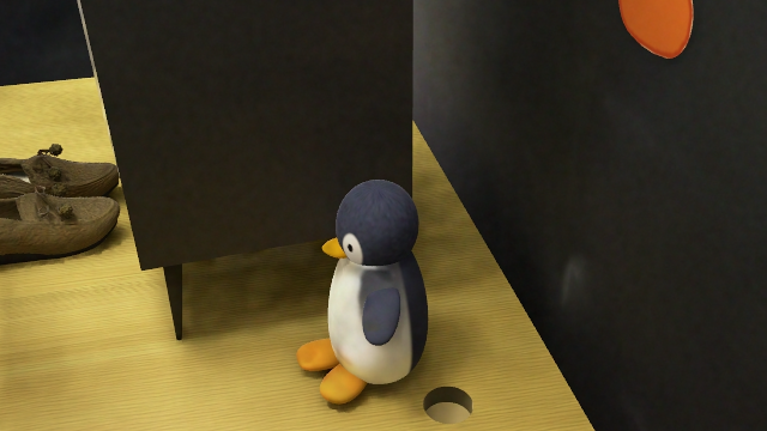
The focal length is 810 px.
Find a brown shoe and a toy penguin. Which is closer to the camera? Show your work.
Brown shoe: at (82, 230), depth ≈ 111.2 cm
Toy penguin: at (369, 275), depth ≈ 83.8 cm
Depths: 83.8 < 111.2
Closer to the camera: toy penguin
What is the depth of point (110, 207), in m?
1.139
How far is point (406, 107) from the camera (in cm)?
88.4
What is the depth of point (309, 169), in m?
0.891
